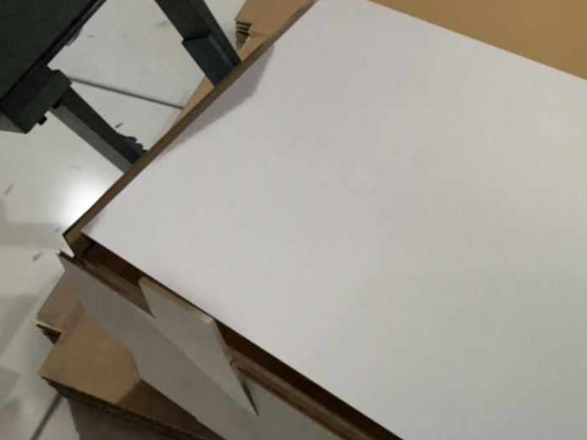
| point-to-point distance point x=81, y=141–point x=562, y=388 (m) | 0.37 |
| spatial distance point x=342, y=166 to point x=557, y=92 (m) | 0.11 |
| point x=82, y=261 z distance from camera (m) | 0.18 |
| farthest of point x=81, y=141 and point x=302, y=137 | point x=81, y=141 |
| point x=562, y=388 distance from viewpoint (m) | 0.14 |
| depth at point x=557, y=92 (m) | 0.22 |
